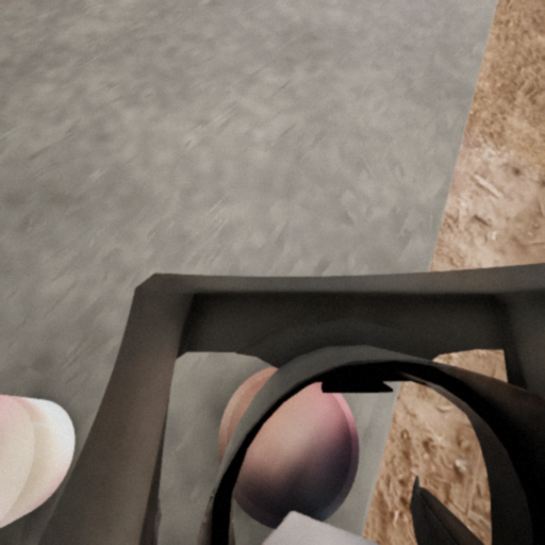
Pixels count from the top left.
Are my finger tips less than 0.51 inches off from point column 340, row 480?
[1] Yes [2] No
Answer: [2] No
Measure the sideways offset of point column 318, row 474 from the jaws. (Unit: inches)
Answer: Right 0.5 inches
need to line the fingers up with point column 331, row 492, which way, left or right?
[1] left [2] right
Answer: [2] right
Looking down the gripper's axis, how far ahead of the tips is point column 318, row 474? (Unit: inches)
Answer: 0.6 inches
